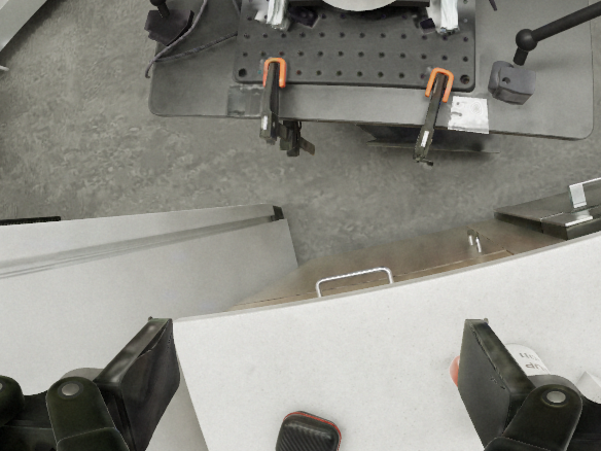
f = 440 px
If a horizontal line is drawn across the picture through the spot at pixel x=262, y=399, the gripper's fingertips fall above it.
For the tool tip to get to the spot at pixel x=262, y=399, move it 8 centimetres left, 26 centimetres down and 33 centimetres forward.
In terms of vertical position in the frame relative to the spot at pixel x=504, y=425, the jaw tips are further up.
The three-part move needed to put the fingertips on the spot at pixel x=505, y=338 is 20 centimetres right, 17 centimetres down and 29 centimetres forward.
